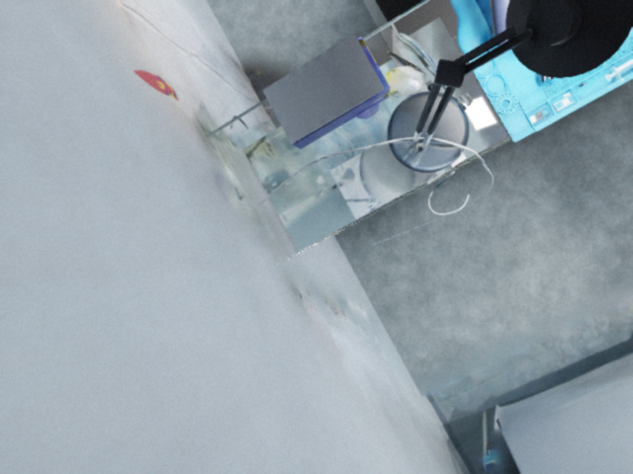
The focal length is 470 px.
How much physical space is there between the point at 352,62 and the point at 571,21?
0.377 metres

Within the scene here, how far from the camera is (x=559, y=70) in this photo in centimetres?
58.6

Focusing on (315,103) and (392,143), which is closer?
(315,103)

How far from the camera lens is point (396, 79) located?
34.98 inches

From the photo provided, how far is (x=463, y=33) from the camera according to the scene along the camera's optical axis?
0.859m

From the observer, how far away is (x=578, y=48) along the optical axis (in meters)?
0.548

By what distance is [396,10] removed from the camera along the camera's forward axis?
1.684m

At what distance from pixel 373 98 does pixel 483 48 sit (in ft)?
1.018

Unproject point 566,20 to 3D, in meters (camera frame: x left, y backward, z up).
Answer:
(-0.269, -0.511, 0.234)

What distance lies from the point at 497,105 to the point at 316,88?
1.104ft

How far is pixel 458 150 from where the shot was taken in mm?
868

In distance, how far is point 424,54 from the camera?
879 mm

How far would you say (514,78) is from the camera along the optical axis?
2.834 feet

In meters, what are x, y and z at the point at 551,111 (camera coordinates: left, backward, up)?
(-0.424, -0.856, 0.228)

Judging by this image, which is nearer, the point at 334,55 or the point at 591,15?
the point at 591,15

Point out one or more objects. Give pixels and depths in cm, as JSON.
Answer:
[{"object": "rectangular box", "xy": [341, 71], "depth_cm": 81.7}]

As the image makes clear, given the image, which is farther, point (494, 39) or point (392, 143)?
point (392, 143)

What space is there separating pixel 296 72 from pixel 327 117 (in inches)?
3.80
